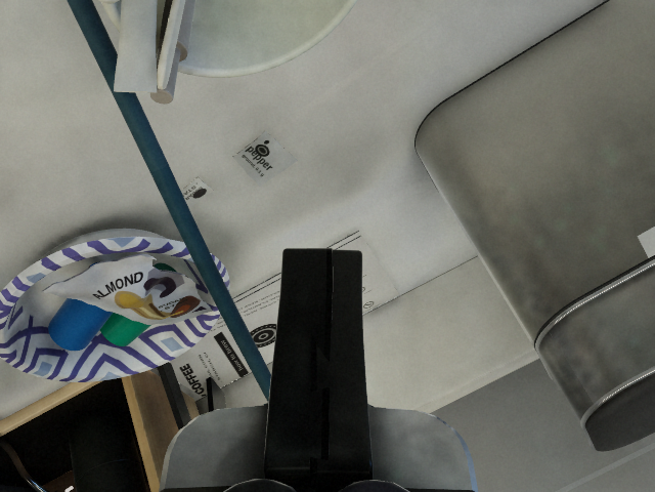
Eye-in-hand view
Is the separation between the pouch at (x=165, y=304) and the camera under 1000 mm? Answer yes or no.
Yes
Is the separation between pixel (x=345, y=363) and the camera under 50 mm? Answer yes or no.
No
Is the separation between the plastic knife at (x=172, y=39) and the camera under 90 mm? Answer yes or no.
No
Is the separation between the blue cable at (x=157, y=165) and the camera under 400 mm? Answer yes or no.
Yes
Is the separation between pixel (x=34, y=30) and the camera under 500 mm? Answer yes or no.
Yes
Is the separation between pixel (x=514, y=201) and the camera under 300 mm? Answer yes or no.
No
